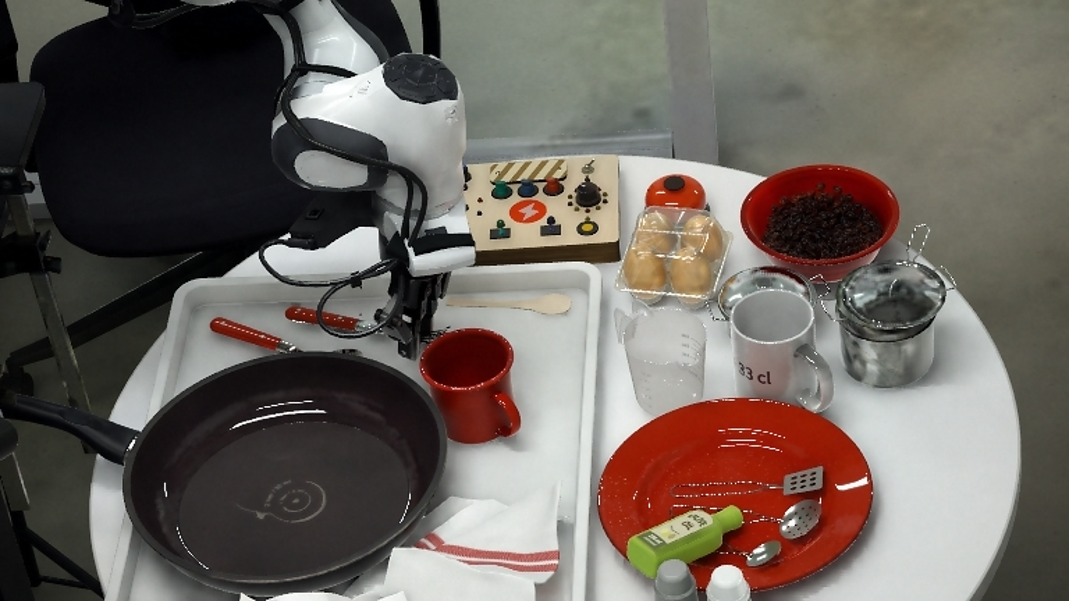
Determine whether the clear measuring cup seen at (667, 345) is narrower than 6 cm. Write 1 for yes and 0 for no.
0

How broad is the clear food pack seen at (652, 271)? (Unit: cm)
10 cm

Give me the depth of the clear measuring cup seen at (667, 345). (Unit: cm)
276 cm

